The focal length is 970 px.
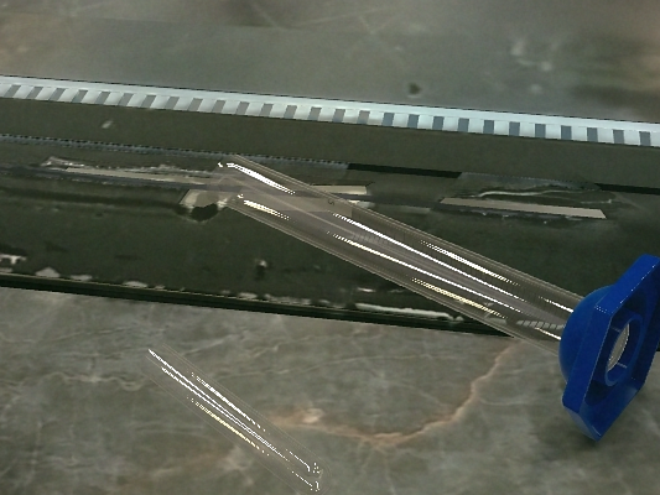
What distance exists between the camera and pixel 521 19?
491mm

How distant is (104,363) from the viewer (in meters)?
0.323

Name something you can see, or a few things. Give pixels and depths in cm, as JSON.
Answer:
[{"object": "clear glass tube", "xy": [295, 463], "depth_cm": 27.6}, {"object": "clear measuring cylinder", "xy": [607, 344], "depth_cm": 27.8}]

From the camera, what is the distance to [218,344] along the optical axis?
12.92 inches

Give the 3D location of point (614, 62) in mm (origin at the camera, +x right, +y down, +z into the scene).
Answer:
(134, -87, 456)

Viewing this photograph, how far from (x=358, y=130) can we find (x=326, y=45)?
77mm

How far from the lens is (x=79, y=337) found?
33.2cm

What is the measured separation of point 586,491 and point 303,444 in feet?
0.275

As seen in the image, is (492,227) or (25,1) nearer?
(492,227)

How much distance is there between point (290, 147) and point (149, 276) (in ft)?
0.296

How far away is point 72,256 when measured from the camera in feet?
1.194

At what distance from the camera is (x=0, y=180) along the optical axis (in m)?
0.402

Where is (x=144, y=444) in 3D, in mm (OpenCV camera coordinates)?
(-57, 60, 297)

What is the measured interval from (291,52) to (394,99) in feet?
0.212

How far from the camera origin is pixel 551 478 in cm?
28.4

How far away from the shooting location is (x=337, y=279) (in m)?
0.351

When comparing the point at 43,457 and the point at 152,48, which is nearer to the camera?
the point at 43,457

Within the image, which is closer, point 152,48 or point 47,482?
point 47,482
